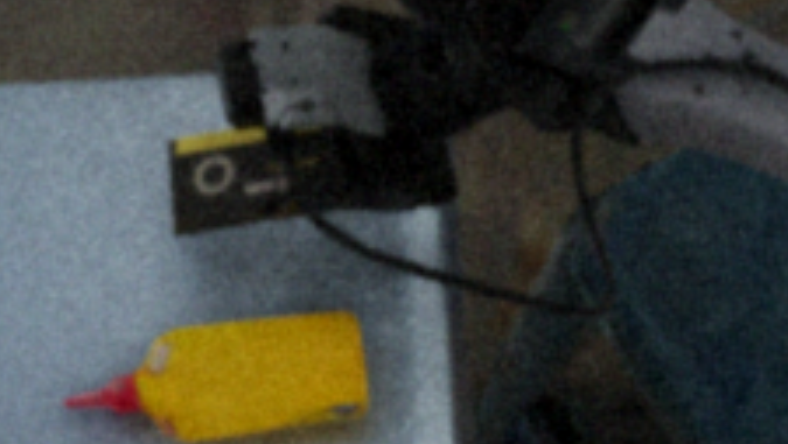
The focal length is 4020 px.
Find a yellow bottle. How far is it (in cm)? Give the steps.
Position in the image: (271, 393)
Edge pixels: (136, 392), (363, 359)
Size in the image = sqrt((363 - 136)^2 + (392 - 359)^2) = 229 px
Physical size: about 12.1 cm
Depth = focal length * physical size / size in the image = 4020 * 12.1 / 229 = 212.4 cm
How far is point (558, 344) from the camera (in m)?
2.56
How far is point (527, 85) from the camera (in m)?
1.92
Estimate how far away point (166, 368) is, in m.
2.10
